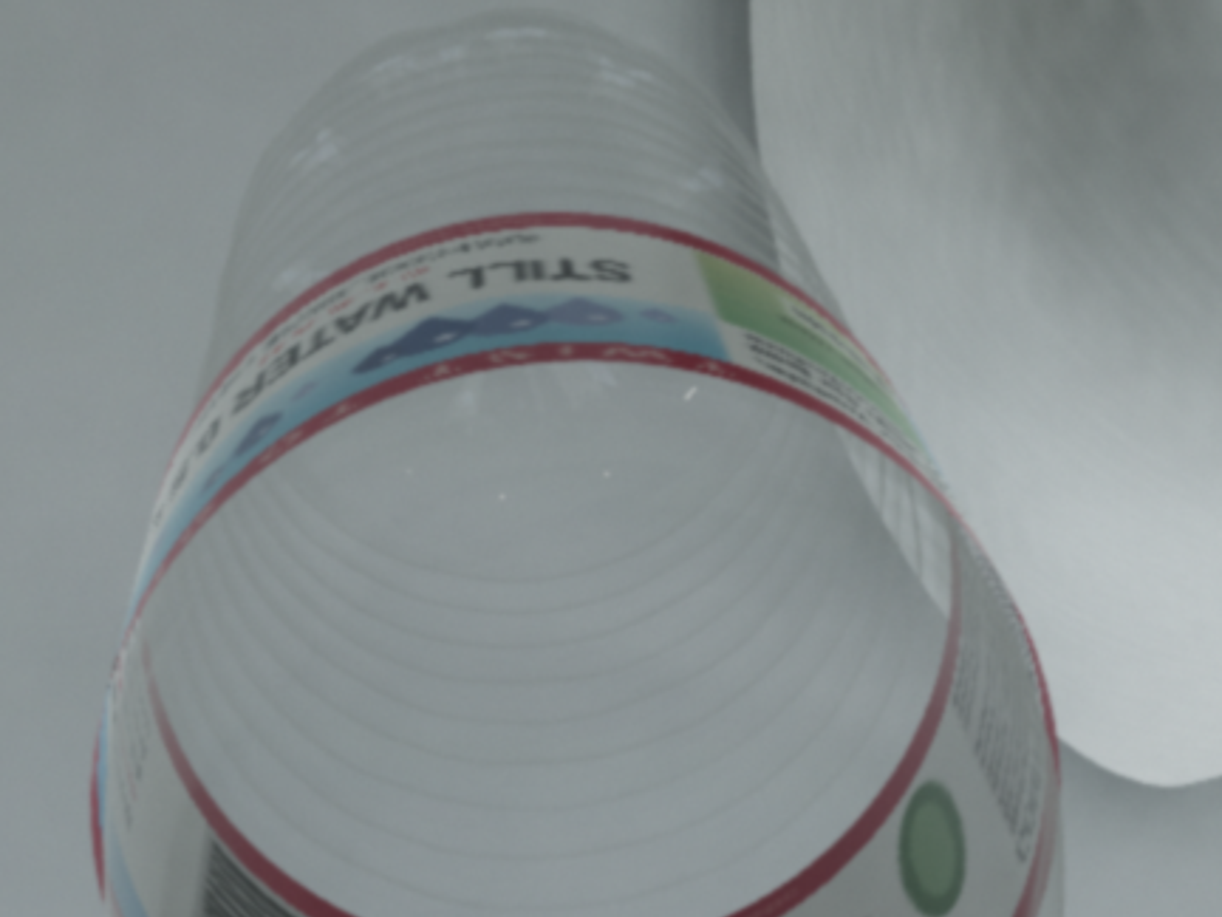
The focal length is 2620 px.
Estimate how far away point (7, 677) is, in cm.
31.9
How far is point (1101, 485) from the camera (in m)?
0.232
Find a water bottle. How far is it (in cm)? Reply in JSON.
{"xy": [473, 641], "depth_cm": 14.2}
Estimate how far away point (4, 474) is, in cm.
31.0
